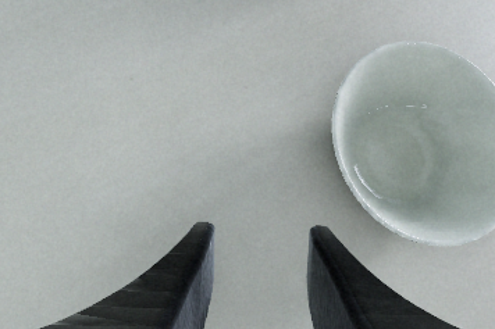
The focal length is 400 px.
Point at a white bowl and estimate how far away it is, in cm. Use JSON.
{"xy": [459, 133], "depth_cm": 28.9}
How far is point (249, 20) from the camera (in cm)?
29.3
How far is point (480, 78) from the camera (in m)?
0.27
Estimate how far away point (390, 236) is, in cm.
27.8
